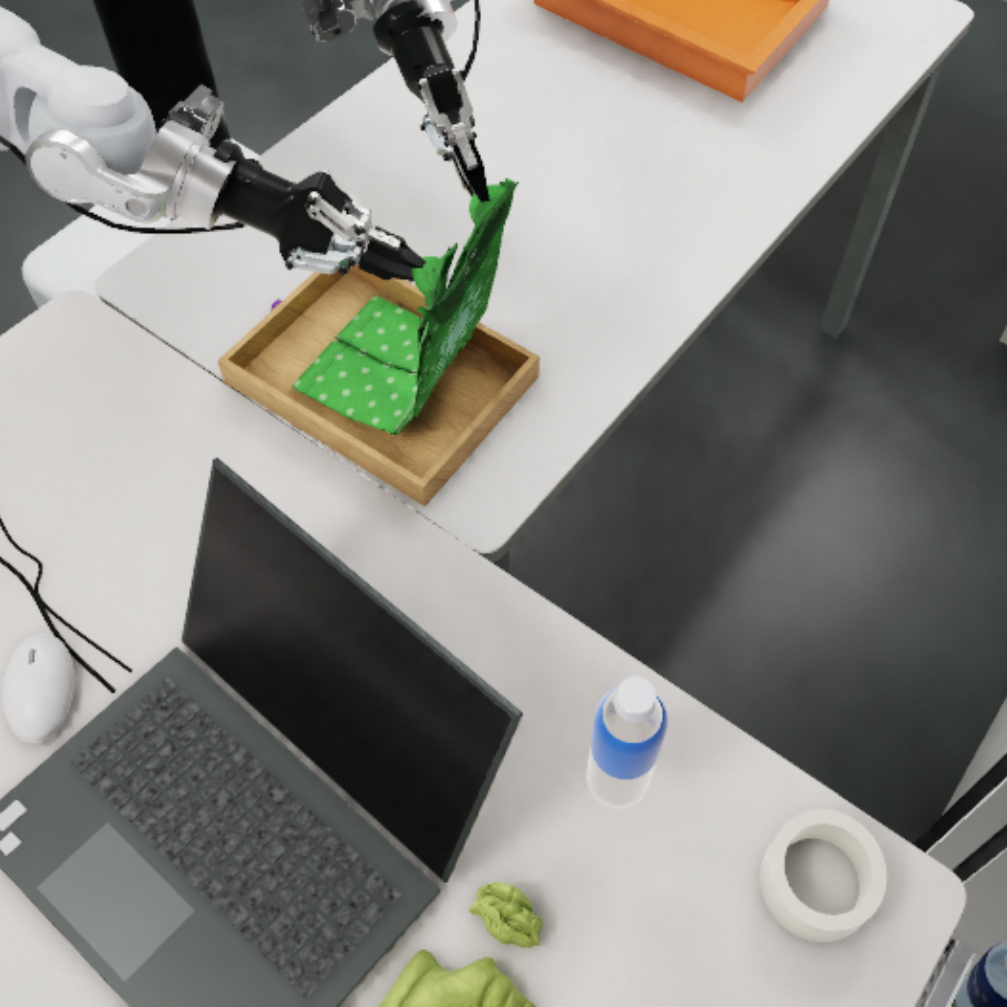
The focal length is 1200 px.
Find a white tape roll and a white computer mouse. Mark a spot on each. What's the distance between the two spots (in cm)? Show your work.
White tape roll: at (780, 902), depth ≈ 104.1 cm
White computer mouse: at (41, 703), depth ≈ 109.9 cm
Difference in the image plane ≈ 68.6 cm
Depth difference = 109.9 − 104.1 = 5.8 cm
Distance = √(difference in the image plane² + depth difference²) = √(68.6² + 5.8²) = 68.8 cm
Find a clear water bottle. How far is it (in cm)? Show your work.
Location: (619, 782)
Edges: (591, 733), (660, 750)
Size in pixels = √((660 − 591)² + (750 − 733)²) = 71 px
Real size ≈ 5.8 cm
Depth = focal length × real size ÷ size in pixels = 1200 × 5.8 ÷ 71 = 98.0 cm
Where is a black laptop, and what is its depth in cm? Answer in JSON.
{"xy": [131, 858], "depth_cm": 104.6}
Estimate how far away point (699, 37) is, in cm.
162.6
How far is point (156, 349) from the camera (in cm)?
136.2
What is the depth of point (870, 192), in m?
2.11
